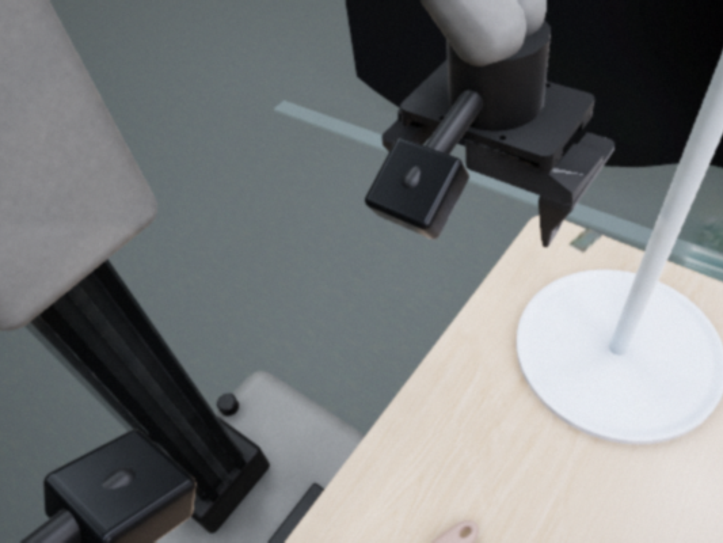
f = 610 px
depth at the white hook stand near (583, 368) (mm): 625
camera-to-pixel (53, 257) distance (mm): 488
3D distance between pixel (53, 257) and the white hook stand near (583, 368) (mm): 507
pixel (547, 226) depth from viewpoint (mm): 379
